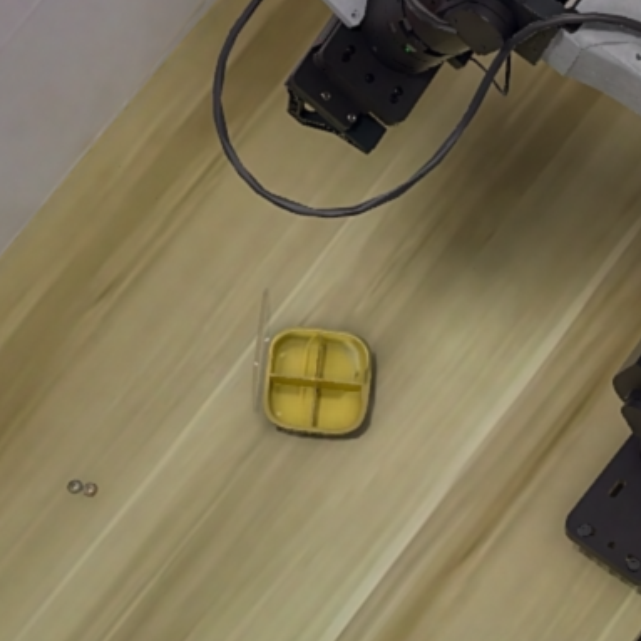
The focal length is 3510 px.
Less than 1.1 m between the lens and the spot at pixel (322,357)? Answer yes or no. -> No
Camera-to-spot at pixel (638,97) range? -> Approximately 1.92 m
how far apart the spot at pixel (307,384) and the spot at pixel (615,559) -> Approximately 0.24 m
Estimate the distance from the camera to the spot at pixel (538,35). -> Approximately 1.91 m
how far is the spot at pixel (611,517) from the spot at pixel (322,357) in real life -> Approximately 0.23 m
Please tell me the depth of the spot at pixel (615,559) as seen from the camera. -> Approximately 2.29 m
